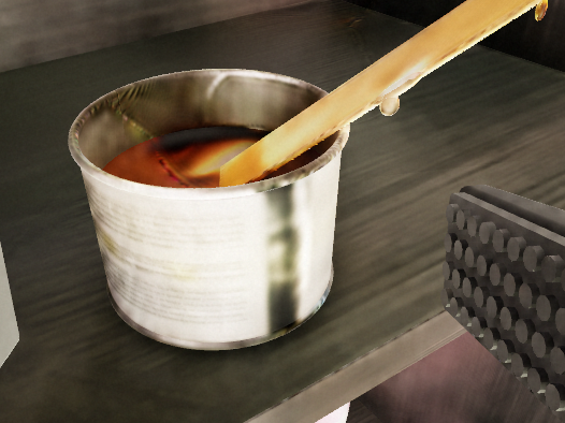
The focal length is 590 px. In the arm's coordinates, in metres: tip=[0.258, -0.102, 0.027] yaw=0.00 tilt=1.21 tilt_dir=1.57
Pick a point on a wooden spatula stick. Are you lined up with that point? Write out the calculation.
Wooden spatula stick: pixel (386, 82)
Going straight down, the gripper lands at: (234, 400)
Error right in the picture: about 0.040 m
Error up in the picture: about 0.041 m
Picture right, in the arm's axes = (cos(yaw), sin(yaw)) = (cos(0.00), sin(0.00)) = (1.000, 0.000)
Picture up, in the arm's axes = (-sin(yaw), cos(yaw)) = (0.000, 1.000)
Move = error right * picture right + error up * picture up = 0.040 * (1.000, 0.000) + 0.041 * (0.000, 1.000) = (0.040, 0.041) m
Goal = tip + move = (0.258, -0.102) + (0.040, 0.041) = (0.298, -0.061) m
Length of the move = sqrt(0.040^2 + 0.041^2) = 0.057 m
Lined up (within 0.02 m)? 0.057 >= 0.02, so no
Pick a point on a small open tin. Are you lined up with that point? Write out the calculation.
Small open tin: pixel (185, 260)
Going straight down, the gripper lands at: (234, 400)
Error right in the picture: about -0.008 m
Error up in the picture: about 0.017 m
Picture right, in the arm's axes = (cos(yaw), sin(yaw)) = (cos(0.00), sin(0.00)) = (1.000, 0.000)
Picture up, in the arm's axes = (-sin(yaw), cos(yaw)) = (0.000, 1.000)
Move = error right * picture right + error up * picture up = -0.008 * (1.000, 0.000) + 0.017 * (0.000, 1.000) = (-0.008, 0.017) m
Goal = tip + move = (0.258, -0.102) + (-0.008, 0.017) = (0.250, -0.085) m
Length of the move = sqrt((-0.008)^2 + 0.017^2) = 0.019 m
Lined up (within 0.02 m)? 0.019 < 0.02, so yes
